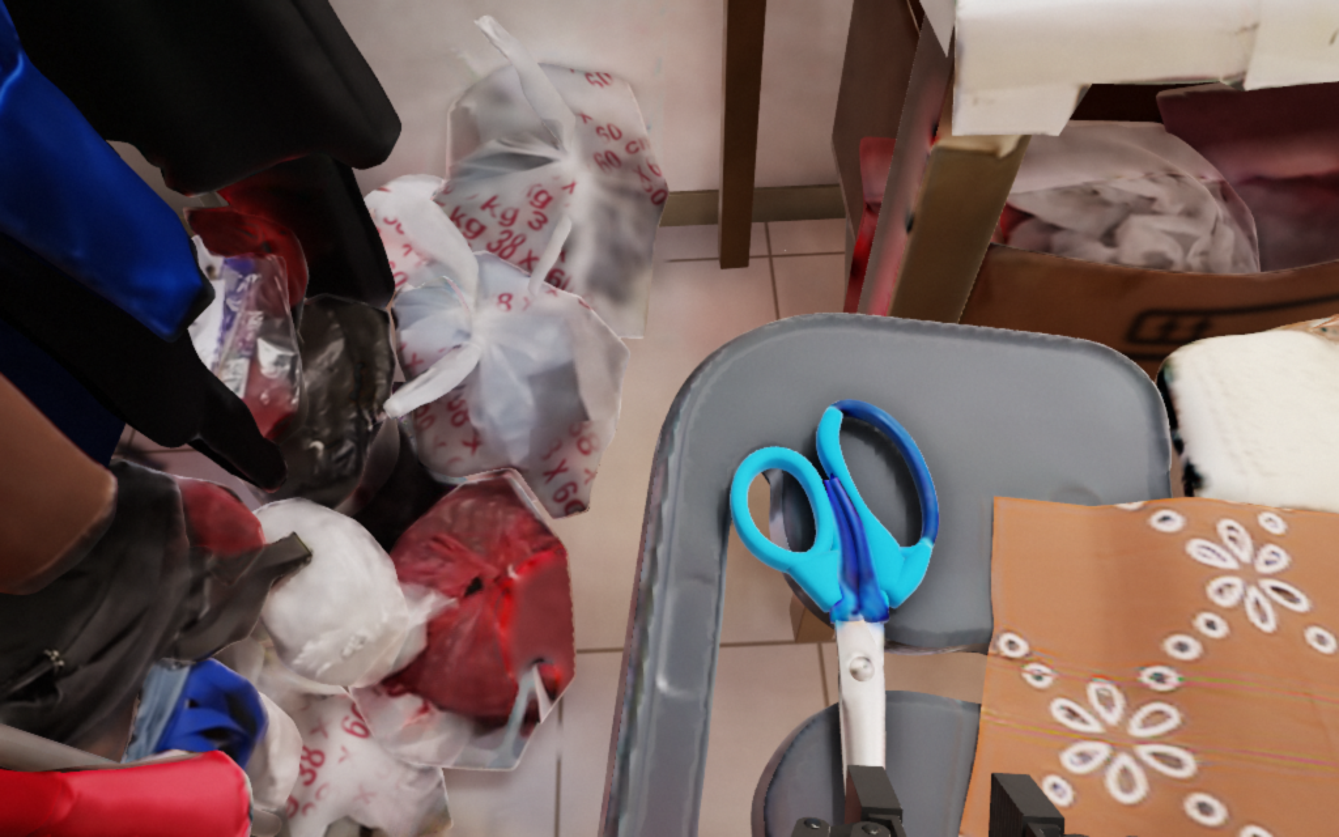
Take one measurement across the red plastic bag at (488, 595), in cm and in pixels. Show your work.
Physical span: about 35.4 cm
Edge pixels: (436, 766), (522, 487)
Apparent span = sqrt((522 - 436)^2 + (766 - 487)^2) = 292 px
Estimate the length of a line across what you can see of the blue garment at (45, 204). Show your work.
Physical span: about 7.4 cm
Edge pixels: (4, 239), (113, 149)
Apparent span = sqrt((113 - 4)^2 + (239 - 149)^2) = 141 px
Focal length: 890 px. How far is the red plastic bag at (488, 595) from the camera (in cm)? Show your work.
Distance = focal length * physical span / apparent span = 890 * 35.4 / 292 = 107.9 cm
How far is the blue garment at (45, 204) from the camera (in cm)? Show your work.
Distance = focal length * physical span / apparent span = 890 * 7.4 / 141 = 46.7 cm
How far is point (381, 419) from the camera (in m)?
1.101
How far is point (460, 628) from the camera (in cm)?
105.2
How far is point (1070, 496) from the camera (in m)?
0.322
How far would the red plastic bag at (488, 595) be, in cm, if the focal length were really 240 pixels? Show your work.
Distance = focal length * physical span / apparent span = 240 * 35.4 / 292 = 29.1 cm
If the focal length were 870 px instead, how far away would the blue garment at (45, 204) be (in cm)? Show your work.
Distance = focal length * physical span / apparent span = 870 * 7.4 / 141 = 45.7 cm
